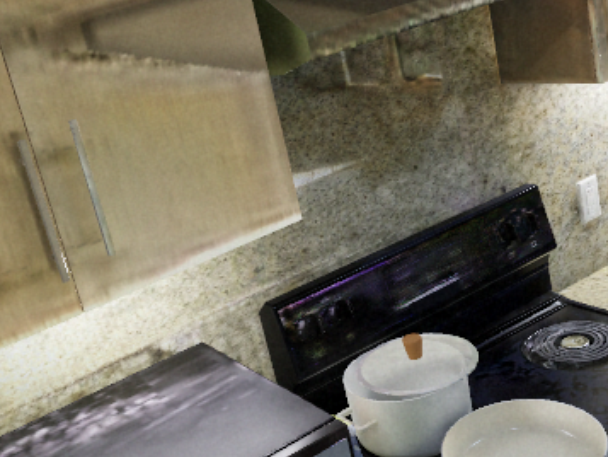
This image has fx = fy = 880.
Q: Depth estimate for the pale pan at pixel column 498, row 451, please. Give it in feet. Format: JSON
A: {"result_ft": 5.2}
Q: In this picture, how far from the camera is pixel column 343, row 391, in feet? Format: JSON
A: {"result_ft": 6.1}
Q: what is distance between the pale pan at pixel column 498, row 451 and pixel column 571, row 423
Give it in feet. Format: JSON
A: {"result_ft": 0.5}
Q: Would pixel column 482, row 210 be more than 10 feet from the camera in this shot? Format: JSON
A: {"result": false}
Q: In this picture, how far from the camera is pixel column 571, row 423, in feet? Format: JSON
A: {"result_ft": 5.2}
